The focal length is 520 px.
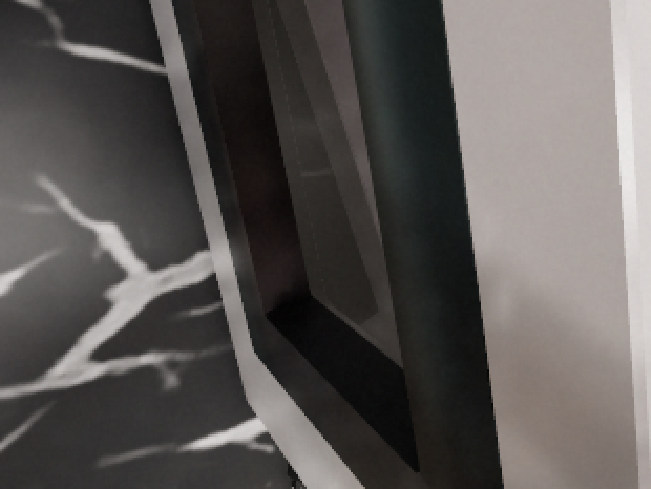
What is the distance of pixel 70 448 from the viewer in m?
0.313

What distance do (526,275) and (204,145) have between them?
181mm

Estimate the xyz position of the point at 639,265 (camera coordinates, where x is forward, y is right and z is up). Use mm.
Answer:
(59, 39, -3)

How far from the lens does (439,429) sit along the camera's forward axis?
12.4 cm

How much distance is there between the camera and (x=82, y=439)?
31.4 centimetres

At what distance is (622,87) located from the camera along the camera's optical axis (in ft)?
0.163

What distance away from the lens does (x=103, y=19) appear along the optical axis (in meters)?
0.253

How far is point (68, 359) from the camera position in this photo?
0.299 meters

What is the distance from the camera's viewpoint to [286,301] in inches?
9.25

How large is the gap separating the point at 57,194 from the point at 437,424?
21.0cm

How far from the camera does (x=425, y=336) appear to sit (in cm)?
11.5

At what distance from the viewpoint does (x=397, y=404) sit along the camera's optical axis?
16.8 centimetres

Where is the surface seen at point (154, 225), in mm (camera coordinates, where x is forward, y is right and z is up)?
(294, -73, 16)

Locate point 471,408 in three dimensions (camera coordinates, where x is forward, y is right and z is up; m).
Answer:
(0.108, 0.031, -0.030)
